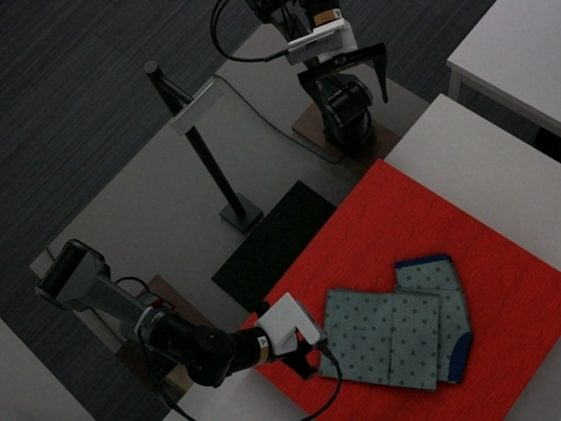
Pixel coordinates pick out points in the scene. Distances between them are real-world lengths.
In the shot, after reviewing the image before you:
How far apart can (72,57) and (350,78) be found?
172.4 centimetres

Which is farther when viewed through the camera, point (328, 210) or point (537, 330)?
point (328, 210)

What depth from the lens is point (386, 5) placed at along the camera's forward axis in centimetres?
240.8

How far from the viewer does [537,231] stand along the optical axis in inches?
48.92

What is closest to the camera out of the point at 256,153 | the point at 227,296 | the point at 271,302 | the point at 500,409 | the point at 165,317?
the point at 165,317

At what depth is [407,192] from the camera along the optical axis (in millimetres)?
1237

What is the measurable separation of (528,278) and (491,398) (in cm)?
23.3

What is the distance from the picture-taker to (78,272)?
0.878m

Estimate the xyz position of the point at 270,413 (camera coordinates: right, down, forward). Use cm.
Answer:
(-1.9, 40.0, 119.8)

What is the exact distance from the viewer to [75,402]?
6.559 feet

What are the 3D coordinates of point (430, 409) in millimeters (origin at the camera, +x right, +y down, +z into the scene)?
(267, 353, 1079)

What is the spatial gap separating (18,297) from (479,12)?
2.024 metres

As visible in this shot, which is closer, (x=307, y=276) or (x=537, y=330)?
(x=537, y=330)

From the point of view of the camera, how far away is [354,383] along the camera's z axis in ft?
3.665

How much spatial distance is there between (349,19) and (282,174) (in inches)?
48.01

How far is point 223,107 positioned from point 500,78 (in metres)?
0.661

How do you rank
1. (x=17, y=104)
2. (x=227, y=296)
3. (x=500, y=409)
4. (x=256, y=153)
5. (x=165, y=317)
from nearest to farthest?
1. (x=165, y=317)
2. (x=500, y=409)
3. (x=227, y=296)
4. (x=256, y=153)
5. (x=17, y=104)

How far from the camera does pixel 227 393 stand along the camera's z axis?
1.226m

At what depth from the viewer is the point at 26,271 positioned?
2239mm

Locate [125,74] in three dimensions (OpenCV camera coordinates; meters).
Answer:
(-0.637, -0.558, 2.498)

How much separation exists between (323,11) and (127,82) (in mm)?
1697

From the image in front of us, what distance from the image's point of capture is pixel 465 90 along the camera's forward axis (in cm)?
156.2

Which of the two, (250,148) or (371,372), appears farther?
(250,148)
